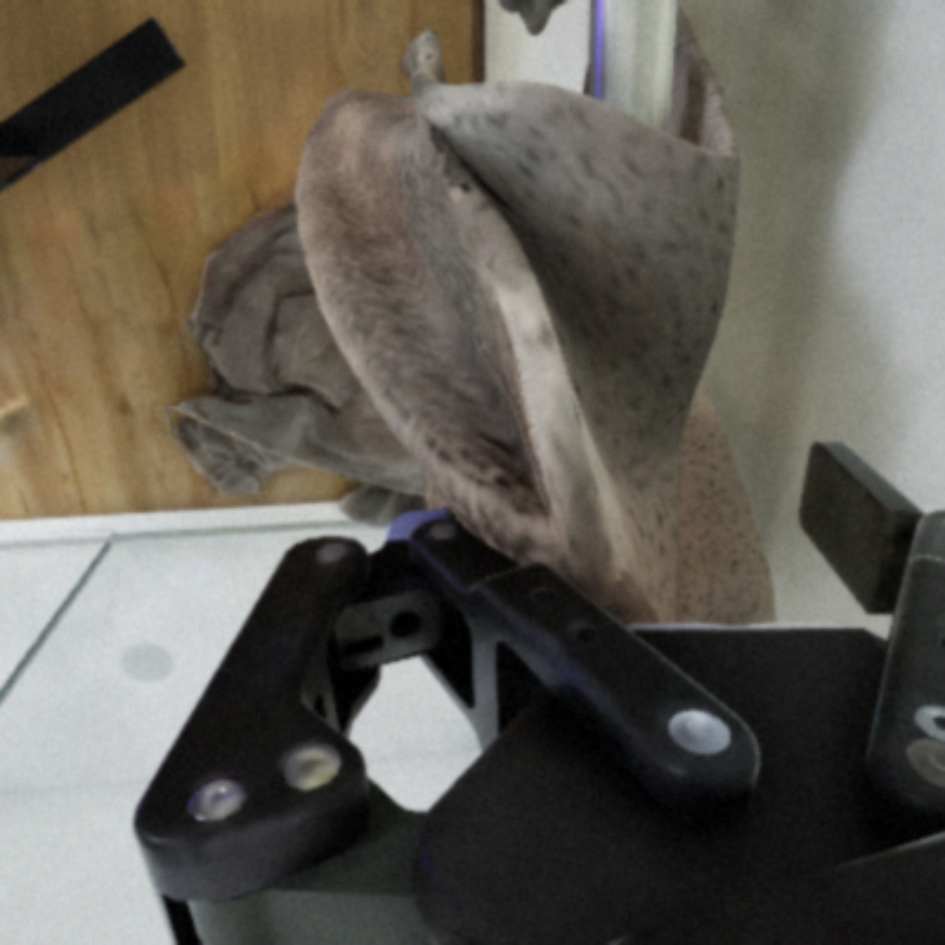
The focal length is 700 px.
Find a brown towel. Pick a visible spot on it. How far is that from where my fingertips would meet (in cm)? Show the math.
Where the fingertips would meet: at (638, 468), depth ~ 17.1 cm
Brown towel: at (558, 398), depth ~ 8.9 cm
Ahead = object depth - fingertip depth = 8.9 - 17.1 = -8.2 cm
Right of the fingertips ~ -2.9 cm
Down from the fingertips ~ -0.8 cm
Distance = sqrt(ahead**2 + right**2 + down**2) = sqrt((-8.2)**2 + (-2.9)**2 + (-0.8)**2) = 8.7 cm
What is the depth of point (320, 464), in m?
1.325
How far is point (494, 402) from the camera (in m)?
0.130
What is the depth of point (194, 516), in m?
1.419
